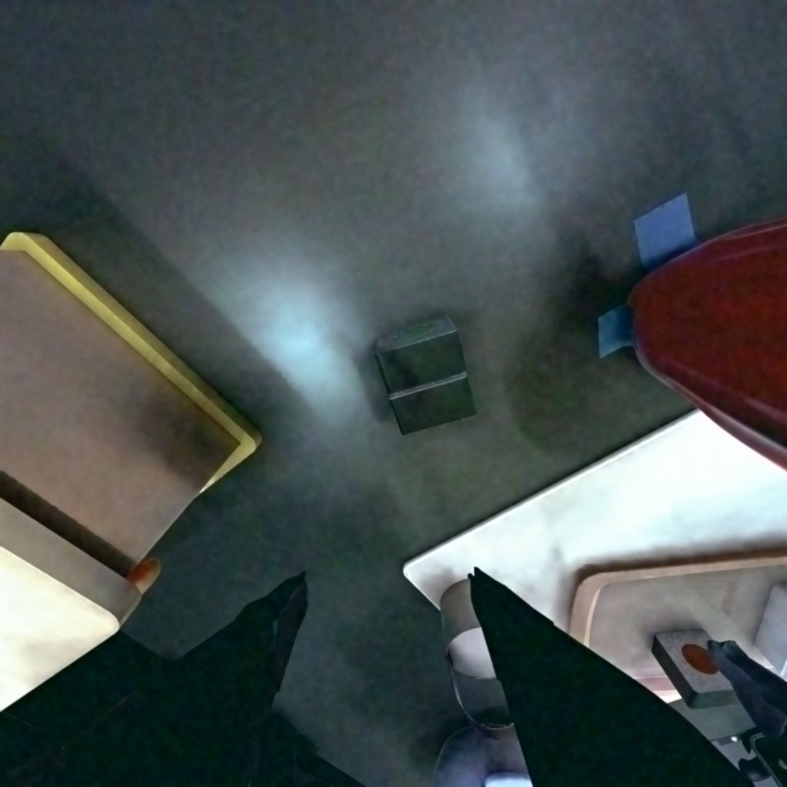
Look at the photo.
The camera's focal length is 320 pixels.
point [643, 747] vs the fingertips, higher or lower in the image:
lower
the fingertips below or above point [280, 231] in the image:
below
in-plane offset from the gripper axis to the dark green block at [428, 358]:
0.017 m to the right and 0.077 m up
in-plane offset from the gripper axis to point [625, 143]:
0.103 m to the right and 0.167 m up
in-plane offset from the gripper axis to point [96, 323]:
0.144 m to the left and 0.090 m up
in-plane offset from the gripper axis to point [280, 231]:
0.052 m to the left and 0.133 m up
